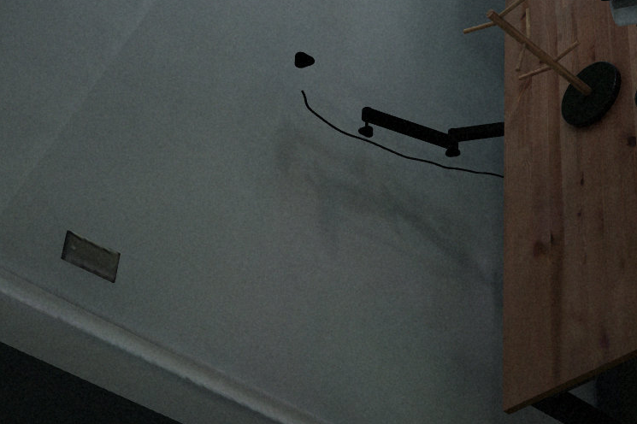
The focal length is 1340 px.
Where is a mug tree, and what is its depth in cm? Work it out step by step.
Pixel: (580, 103)
Endpoints: (493, 9), (608, 109)
Apparent size = sqrt((608 - 493)^2 + (109 - 9)^2) = 152 px
True size ≈ 32.8 cm
Depth = focal length * true size / apparent size = 1340 * 32.8 / 152 = 289.2 cm
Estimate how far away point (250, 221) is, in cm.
276.7
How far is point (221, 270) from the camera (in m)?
2.649
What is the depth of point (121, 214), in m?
2.527
